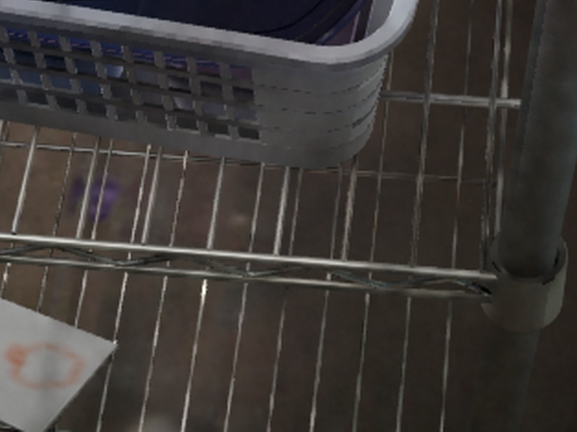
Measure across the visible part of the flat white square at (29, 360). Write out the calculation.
True size: about 8.7 cm
Opposite edges: (0, 421), (51, 318)
Size in pixels = sqrt((51 - 0)^2 + (421 - 318)^2) = 115 px
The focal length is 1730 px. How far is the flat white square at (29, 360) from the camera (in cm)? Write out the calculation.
Distance from the camera = focal length * true size / size in pixels = 1730 * 8.7 / 115 = 130.9 cm
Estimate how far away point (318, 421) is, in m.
1.48
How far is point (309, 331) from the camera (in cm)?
152.4
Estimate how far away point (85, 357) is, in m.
1.24
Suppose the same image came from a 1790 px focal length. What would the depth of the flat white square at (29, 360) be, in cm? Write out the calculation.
Distance from the camera = focal length * true size / size in pixels = 1790 * 8.7 / 115 = 135.4 cm
